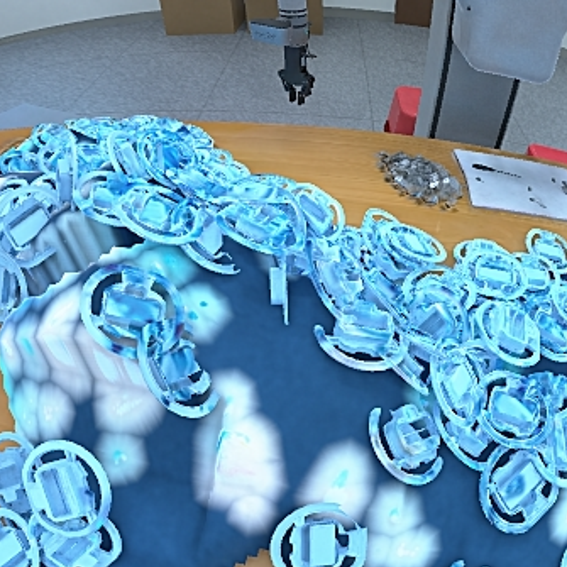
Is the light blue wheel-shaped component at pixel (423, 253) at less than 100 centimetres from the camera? Yes
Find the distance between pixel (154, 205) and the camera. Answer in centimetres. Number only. 45.0
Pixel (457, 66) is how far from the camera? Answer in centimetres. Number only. 89.2
